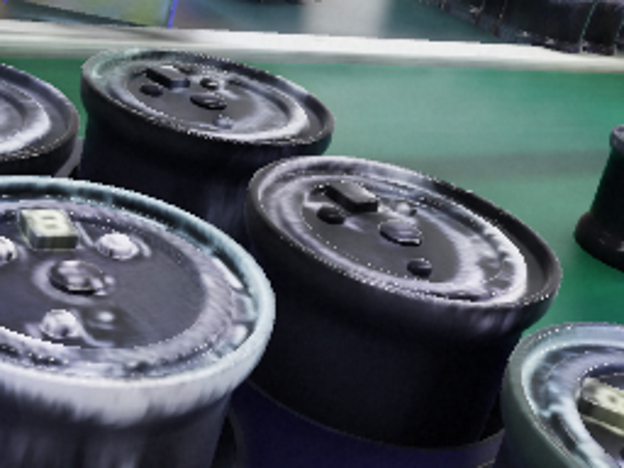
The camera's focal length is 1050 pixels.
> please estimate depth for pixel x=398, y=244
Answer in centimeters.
Approximately 23.5 centimetres.
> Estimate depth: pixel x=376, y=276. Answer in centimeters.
Approximately 21.4 centimetres.
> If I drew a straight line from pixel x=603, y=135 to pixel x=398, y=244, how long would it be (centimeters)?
Approximately 71.8 centimetres.
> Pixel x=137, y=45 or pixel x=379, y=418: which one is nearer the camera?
Pixel x=379, y=418.
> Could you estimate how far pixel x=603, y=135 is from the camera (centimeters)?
Approximately 91.0 centimetres.
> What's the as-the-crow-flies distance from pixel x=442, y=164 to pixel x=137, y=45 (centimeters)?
Approximately 24.5 centimetres.
